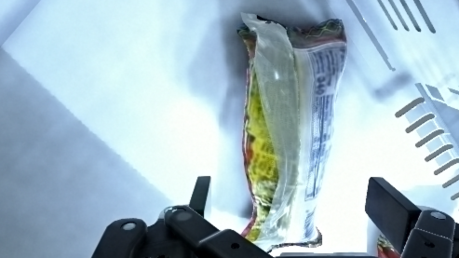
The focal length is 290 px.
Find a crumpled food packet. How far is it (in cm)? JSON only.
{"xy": [276, 68], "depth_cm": 15.7}
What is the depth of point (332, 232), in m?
0.246
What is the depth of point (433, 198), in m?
0.240
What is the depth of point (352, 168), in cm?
22.5
